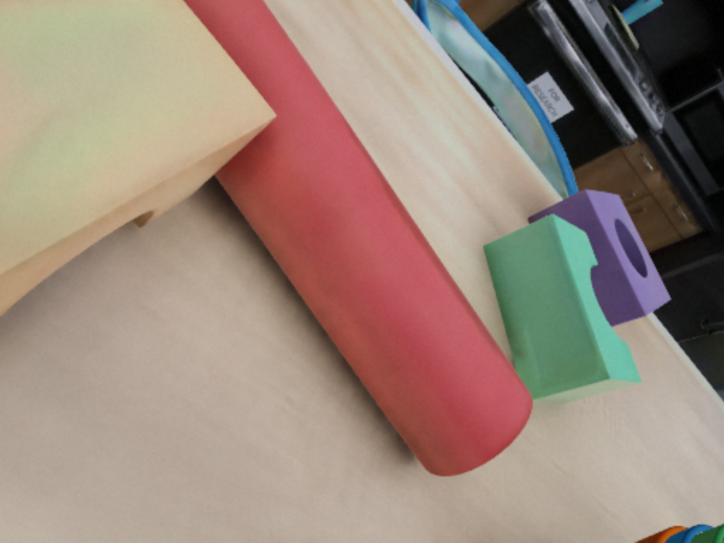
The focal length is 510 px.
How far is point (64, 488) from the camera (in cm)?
9.2
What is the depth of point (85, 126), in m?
0.080
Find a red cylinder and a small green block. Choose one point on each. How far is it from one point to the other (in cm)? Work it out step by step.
Red cylinder: pixel (428, 396), depth ≈ 13.4 cm
Small green block: pixel (557, 323), depth ≈ 21.6 cm
Gap in the image plane ≈ 6.3 cm
Depth gap = 21.6 - 13.4 = 8.2 cm
Distance = sqrt(gap in the image plane^2 + depth gap^2) = sqrt(6.3^2 + 8.2^2) = 10.3 cm
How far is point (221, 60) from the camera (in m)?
0.111
